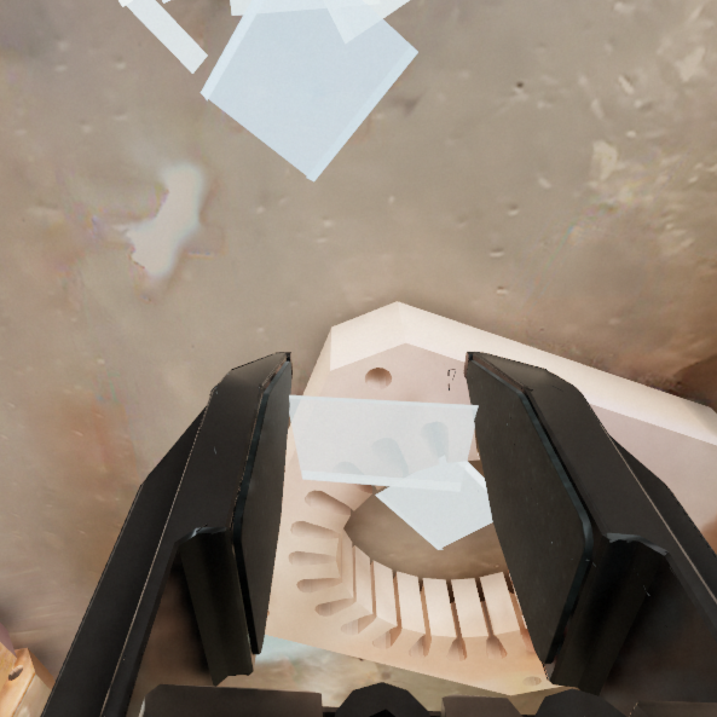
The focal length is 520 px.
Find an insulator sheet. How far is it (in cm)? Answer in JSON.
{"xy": [397, 427], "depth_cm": 10.4}
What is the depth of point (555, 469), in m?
0.062
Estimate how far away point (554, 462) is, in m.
0.063
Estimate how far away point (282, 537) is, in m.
0.161
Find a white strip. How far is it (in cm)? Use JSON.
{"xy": [158, 28], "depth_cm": 11.2}
